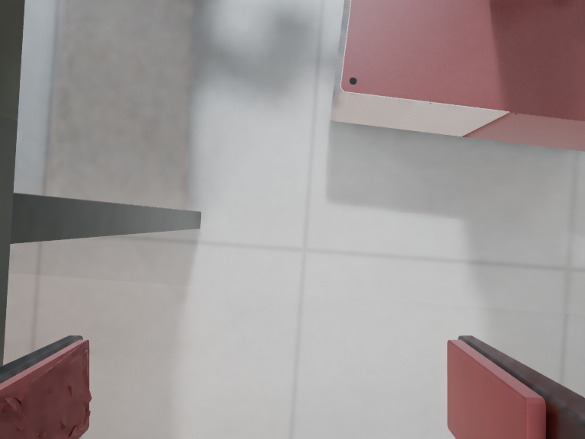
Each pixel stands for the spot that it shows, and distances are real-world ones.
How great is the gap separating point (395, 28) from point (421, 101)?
0.131m

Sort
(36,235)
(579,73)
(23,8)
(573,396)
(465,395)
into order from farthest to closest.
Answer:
(579,73) → (36,235) → (23,8) → (465,395) → (573,396)

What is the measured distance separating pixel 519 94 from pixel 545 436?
901mm

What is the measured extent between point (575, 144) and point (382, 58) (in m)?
0.482

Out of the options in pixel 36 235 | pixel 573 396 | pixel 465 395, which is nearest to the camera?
pixel 573 396

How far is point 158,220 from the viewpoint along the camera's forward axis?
816mm

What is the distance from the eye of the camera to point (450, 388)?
0.122m

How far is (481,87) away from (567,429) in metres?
0.887

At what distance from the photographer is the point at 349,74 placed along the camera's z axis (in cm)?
88.0

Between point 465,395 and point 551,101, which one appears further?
point 551,101

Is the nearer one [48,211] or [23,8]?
[23,8]

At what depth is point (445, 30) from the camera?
2.886ft

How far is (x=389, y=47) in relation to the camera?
34.64 inches

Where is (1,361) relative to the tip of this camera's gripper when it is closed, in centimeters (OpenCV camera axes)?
(-14.3, 3.3, 14.1)

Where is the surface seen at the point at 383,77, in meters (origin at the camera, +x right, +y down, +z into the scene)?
(0.154, -0.240, 0.880)

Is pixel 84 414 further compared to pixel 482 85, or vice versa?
pixel 482 85

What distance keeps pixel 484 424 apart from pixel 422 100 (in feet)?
2.741

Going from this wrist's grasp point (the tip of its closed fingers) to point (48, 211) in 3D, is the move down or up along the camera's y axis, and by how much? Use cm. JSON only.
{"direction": "up", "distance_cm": 4.6}

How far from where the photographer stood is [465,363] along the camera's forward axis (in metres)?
0.111

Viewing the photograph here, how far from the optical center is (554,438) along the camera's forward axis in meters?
0.079

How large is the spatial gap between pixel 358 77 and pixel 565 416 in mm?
851

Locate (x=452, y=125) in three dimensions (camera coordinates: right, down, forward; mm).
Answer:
(316, -186, 1032)

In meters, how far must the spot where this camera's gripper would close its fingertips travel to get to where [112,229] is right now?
0.528

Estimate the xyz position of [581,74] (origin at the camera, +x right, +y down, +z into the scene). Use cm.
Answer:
(48.7, -24.4, 87.8)

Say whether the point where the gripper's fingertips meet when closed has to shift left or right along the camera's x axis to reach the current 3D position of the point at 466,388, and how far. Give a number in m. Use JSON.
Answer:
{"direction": "right", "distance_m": 0.042}

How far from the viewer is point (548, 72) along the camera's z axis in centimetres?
87.8

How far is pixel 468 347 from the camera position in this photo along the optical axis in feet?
0.382
